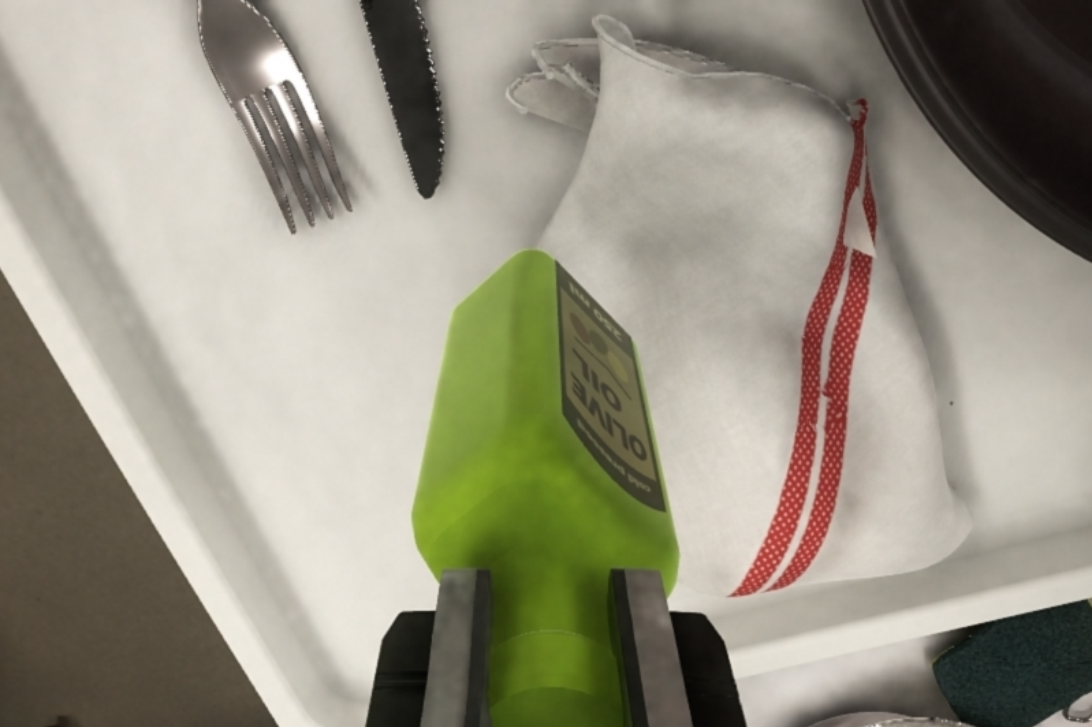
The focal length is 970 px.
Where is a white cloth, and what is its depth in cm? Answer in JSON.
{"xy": [707, 234], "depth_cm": 26.1}
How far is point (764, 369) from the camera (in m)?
0.268
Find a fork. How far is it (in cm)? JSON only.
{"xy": [228, 40], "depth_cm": 27.3}
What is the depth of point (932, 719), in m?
0.357
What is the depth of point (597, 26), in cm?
23.5
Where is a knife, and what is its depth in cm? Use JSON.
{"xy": [388, 33], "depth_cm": 27.3}
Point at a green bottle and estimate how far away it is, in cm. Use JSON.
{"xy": [562, 500], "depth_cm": 13.7}
